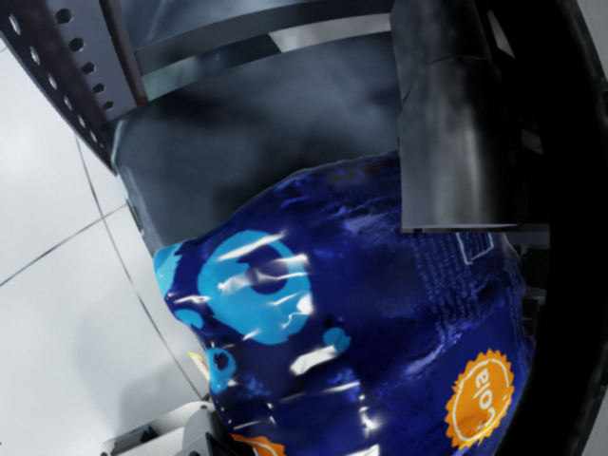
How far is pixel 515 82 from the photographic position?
2.45 inches

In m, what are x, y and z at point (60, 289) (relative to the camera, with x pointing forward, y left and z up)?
(0.829, 0.867, -0.218)

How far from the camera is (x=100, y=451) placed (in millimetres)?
560

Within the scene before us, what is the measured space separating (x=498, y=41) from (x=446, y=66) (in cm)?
36.4

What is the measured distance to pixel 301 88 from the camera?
22.9 cm

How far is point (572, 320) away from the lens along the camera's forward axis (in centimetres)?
1.9

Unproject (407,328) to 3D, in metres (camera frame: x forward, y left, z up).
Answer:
(0.102, -0.037, -0.036)

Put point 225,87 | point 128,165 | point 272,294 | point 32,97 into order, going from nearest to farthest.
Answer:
point 272,294 < point 128,165 < point 225,87 < point 32,97

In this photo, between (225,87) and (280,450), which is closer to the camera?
(280,450)

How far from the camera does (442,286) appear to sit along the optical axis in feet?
0.359

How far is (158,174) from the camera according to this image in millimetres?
189

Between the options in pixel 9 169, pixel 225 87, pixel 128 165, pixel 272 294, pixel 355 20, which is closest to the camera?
pixel 272 294

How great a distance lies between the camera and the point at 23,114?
2.815 ft

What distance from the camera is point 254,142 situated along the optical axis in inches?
8.30

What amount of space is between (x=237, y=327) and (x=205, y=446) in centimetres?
4.4

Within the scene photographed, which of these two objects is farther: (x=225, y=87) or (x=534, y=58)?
(x=225, y=87)

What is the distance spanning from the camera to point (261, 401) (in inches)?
3.74

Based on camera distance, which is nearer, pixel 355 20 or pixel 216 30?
pixel 216 30

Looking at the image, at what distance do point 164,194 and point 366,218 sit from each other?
0.145 metres

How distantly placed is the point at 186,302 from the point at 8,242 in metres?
1.300

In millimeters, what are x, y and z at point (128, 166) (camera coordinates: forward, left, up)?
(184, 121, 42)

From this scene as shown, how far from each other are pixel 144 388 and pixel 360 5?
45.63 inches

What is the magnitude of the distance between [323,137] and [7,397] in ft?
4.858
